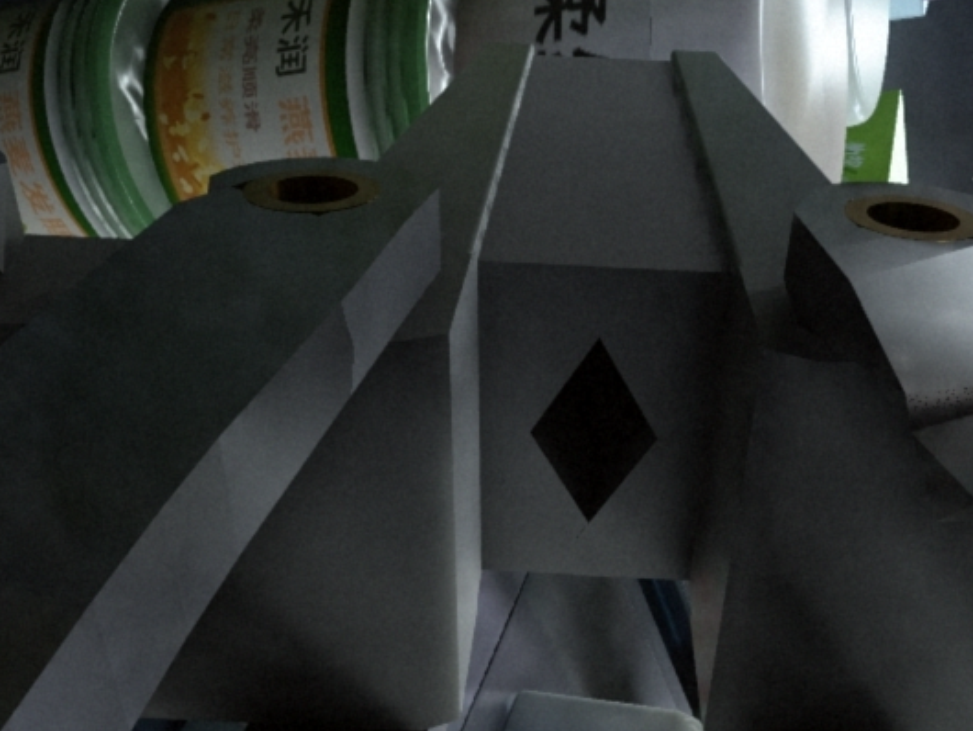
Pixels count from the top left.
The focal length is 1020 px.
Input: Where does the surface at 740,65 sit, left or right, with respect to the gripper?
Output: Right.
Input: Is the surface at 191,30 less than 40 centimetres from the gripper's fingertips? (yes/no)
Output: Yes.
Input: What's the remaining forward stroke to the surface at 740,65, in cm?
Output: 11.2 centimetres.
